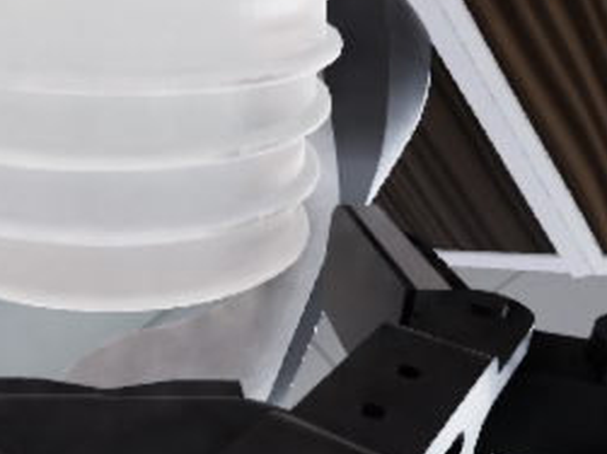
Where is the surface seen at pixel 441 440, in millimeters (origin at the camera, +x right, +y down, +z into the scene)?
(12, 20, 76)

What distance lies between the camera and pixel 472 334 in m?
0.104

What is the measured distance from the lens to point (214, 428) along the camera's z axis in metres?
0.079

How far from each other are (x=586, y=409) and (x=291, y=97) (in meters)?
0.056

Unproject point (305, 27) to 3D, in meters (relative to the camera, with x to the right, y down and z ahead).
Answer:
(-0.001, -0.027, 0.112)

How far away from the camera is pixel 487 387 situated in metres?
0.091

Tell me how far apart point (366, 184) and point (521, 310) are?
0.254 metres

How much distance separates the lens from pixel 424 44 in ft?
1.167

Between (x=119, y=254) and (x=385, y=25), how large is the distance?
250mm

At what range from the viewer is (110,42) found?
3.68 inches

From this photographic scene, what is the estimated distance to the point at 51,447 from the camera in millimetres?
71

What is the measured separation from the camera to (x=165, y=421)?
7.9 cm

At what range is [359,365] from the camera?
0.083 metres

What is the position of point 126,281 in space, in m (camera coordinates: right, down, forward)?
(-0.026, 0.008, 0.108)

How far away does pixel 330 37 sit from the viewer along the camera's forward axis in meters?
0.123
